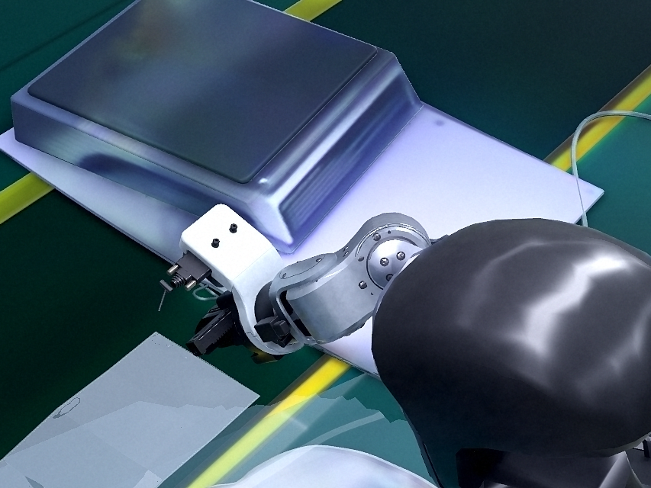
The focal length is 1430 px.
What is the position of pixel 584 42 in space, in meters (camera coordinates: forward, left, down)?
(1.632, -0.296, -0.230)

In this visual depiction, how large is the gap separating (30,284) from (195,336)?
11.80 inches

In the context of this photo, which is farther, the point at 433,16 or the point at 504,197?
the point at 433,16

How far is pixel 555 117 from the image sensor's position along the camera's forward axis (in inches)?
60.00

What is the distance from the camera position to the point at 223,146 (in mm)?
1352

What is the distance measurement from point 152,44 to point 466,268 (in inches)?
36.04

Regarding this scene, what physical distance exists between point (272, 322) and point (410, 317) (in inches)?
16.28

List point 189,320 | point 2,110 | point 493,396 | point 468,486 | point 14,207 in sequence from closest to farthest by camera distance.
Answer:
point 493,396, point 468,486, point 189,320, point 14,207, point 2,110

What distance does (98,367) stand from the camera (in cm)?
123.3

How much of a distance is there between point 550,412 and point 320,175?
0.81 meters

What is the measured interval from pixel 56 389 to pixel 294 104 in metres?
0.38

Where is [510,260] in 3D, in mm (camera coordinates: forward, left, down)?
(603, -78, 7)

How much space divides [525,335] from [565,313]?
1.9 cm

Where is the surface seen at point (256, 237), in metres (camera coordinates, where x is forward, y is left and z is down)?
(1.070, 0.051, -0.005)

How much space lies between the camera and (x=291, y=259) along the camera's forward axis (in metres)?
1.33

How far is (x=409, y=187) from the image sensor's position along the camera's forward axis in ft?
4.64

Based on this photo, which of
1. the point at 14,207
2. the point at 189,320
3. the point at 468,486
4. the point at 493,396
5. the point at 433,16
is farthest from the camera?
the point at 433,16

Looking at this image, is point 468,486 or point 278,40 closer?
point 468,486

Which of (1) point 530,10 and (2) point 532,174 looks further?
(1) point 530,10

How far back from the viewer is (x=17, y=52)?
1.56 meters

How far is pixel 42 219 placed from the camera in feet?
4.49

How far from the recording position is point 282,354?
42.18 inches

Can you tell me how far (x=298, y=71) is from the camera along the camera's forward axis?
4.745 feet
